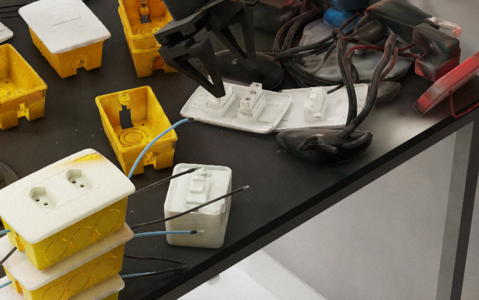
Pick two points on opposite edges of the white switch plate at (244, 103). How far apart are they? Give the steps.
Actual span ≈ 12.1 cm
Opposite edges: (191, 95), (284, 113)
Span in the image = √((284 − 191)² + (113 − 95)²) = 95 px
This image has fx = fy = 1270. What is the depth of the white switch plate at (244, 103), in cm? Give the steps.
Distance from the camera = focal length × actual span ÷ span in the image = 1270 × 12.1 ÷ 95 = 161.8 cm
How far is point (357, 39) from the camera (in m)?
1.552
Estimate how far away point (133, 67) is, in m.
1.628
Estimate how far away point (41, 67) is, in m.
1.629
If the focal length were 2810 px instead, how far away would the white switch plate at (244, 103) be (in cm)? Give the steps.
Distance from the camera = focal length × actual span ÷ span in the image = 2810 × 12.1 ÷ 95 = 357.9 cm
